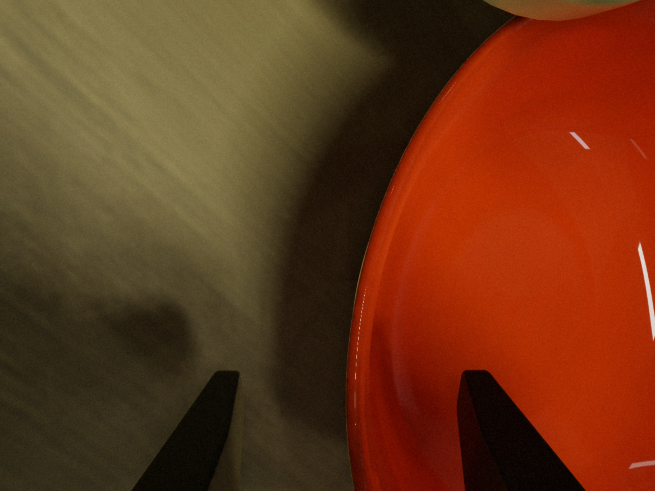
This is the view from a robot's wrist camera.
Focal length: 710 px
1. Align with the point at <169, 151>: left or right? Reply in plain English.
To bring the tool in line with the point at <169, 151>, nudge it left.
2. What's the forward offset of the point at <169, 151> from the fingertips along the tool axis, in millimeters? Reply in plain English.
The fingertips would draw even with the point at <169, 151> after a forward move of 43 millimeters.
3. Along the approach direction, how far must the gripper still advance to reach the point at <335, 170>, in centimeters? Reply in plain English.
Along the gripper's pointing direction, the point at <335, 170> lies ahead of the fingertips by 5.7 centimeters.
